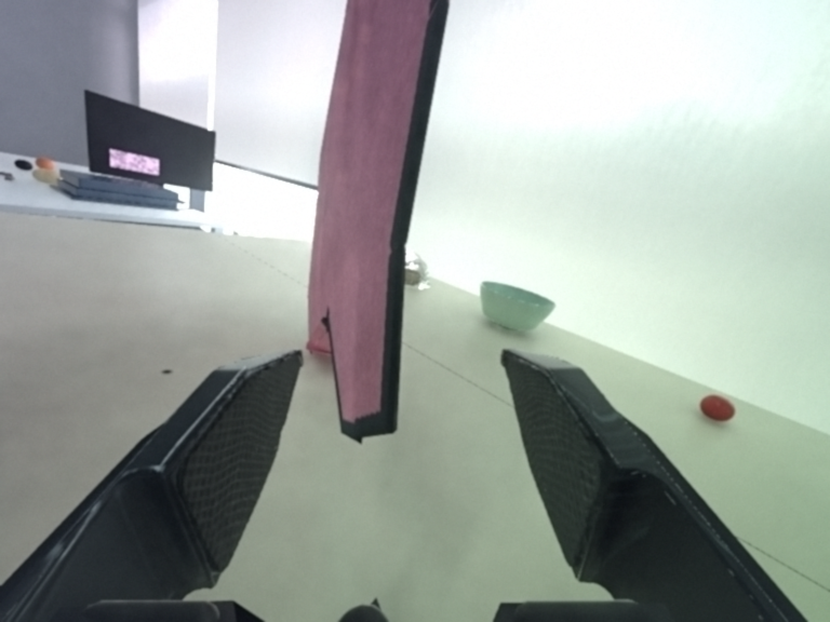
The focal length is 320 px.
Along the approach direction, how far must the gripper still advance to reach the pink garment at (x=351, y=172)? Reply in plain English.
Along the tool axis, the pink garment sits beyond the tool tip by 4.6in.

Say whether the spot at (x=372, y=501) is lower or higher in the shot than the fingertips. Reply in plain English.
In the shot, the spot at (x=372, y=501) appears lower than the fingertips.

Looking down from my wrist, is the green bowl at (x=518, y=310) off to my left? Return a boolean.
false

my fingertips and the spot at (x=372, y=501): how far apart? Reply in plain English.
Measured at the fingertips, my distance to the spot at (x=372, y=501) is 4.9in.

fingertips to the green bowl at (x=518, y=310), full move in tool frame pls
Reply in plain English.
The hand-frame displacement from the fingertips to the green bowl at (x=518, y=310) is 6.7in right, 6.2in down and 15.1in forward.

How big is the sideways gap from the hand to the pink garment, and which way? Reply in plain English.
The left/right displacement of the pink garment relative to the tool tip is 1.3in left.

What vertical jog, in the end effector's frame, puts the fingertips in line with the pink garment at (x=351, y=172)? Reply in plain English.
The up/down offset of the pink garment at (x=351, y=172) from the tool axis, in the gripper frame, is 2.0in up.

